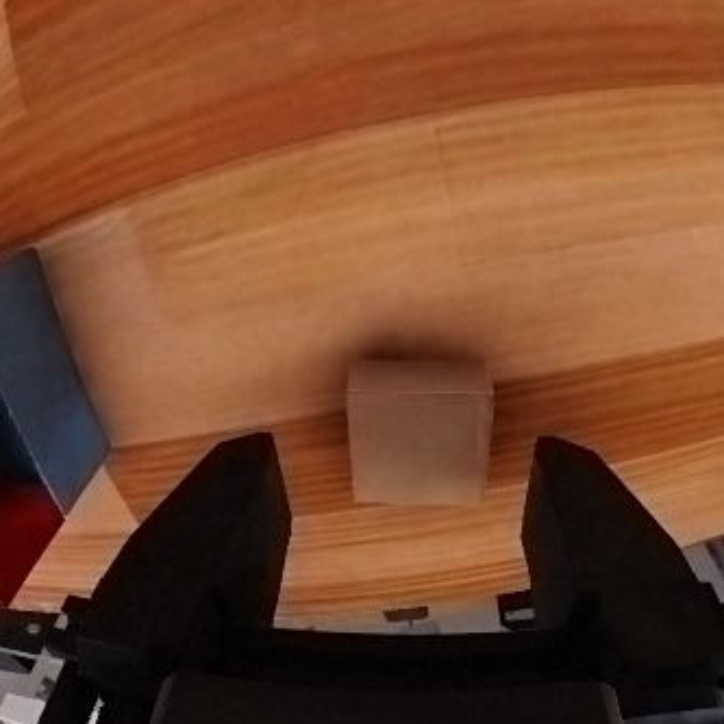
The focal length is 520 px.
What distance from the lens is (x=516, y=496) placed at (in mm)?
132

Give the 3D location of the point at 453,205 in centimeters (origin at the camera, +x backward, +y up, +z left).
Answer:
(-9.9, 3.1, -1.8)

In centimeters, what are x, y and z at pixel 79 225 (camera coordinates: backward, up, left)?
(-10.8, 3.1, 6.6)

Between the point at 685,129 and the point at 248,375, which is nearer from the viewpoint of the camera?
the point at 685,129

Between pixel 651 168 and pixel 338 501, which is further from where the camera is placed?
pixel 338 501

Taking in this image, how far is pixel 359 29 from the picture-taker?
0.279 ft

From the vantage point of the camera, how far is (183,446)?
133 millimetres

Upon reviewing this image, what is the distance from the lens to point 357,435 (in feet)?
0.356

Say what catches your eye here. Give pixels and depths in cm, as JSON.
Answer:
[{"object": "plain wooden block", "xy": [435, 435], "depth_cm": 10.6}]

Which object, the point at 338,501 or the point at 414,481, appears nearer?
the point at 414,481

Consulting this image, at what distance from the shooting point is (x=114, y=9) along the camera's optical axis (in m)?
0.085

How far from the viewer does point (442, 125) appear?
9.2cm

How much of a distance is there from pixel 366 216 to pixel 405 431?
0.044 metres

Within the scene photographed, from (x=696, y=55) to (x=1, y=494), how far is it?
0.170 m

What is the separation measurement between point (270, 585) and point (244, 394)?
0.054m

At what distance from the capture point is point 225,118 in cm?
9.5

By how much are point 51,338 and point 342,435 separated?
7.7cm

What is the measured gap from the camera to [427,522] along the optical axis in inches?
5.44
